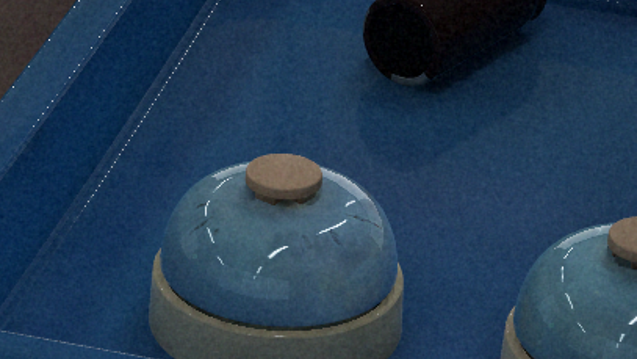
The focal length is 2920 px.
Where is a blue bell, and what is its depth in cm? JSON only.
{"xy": [324, 279], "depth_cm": 73.1}
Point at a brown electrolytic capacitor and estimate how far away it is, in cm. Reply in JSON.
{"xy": [467, 10], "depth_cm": 88.4}
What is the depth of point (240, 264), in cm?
73.1
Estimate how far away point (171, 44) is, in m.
0.900
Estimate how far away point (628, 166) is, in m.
0.849
